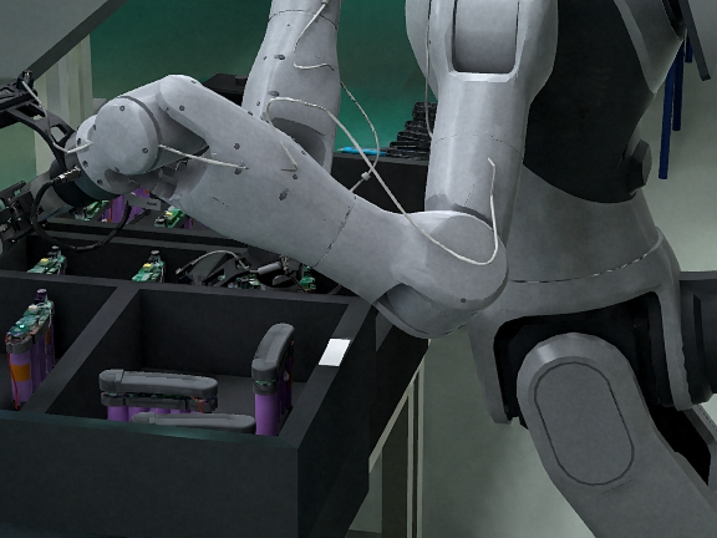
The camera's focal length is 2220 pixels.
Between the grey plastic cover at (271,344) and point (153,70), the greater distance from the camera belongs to point (153,70).
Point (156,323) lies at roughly 2.48 m from the camera.
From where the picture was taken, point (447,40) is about 2.22 m away.
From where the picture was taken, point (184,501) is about 2.16 m away.
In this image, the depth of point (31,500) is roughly 2.20 m.
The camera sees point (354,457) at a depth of 2.43 m.
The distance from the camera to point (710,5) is 2.46 m.
